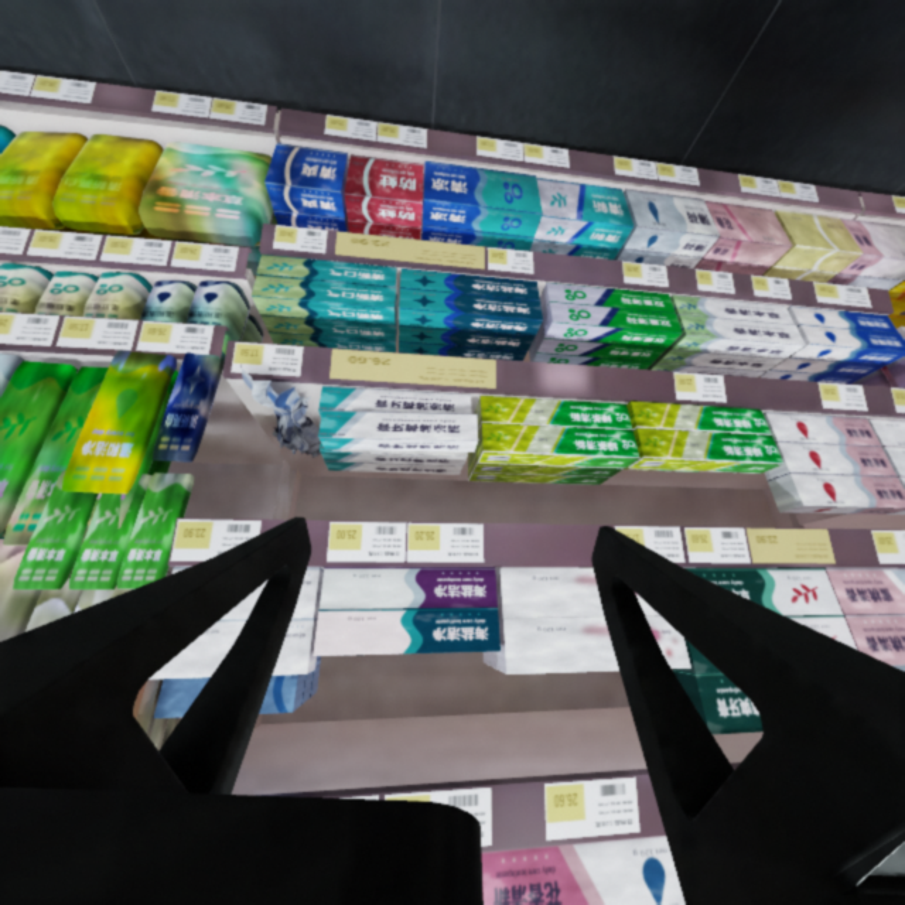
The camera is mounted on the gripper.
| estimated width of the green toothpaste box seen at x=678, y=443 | 5.9 centimetres |
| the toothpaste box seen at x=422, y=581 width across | 4.2 centimetres |
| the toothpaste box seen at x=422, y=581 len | 19.3 centimetres |
